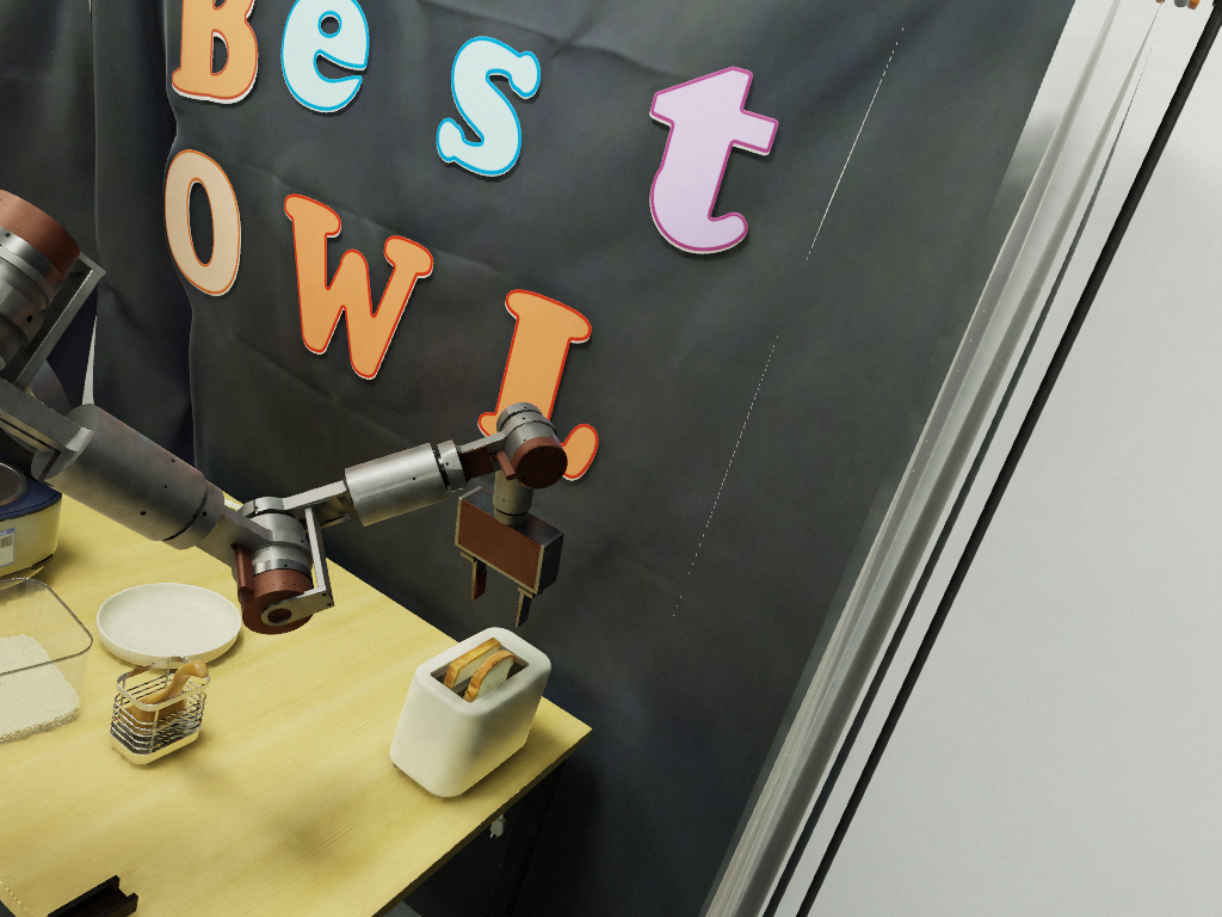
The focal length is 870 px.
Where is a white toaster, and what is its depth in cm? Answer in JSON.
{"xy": [438, 748], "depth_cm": 122.8}
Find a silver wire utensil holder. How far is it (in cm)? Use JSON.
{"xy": [185, 734], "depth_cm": 120.9}
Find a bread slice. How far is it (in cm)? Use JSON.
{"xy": [495, 671], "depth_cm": 125.3}
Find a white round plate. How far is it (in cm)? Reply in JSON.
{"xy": [179, 608], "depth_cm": 147.2}
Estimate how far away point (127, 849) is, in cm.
103.4
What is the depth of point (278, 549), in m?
0.95
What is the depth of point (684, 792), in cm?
149.1
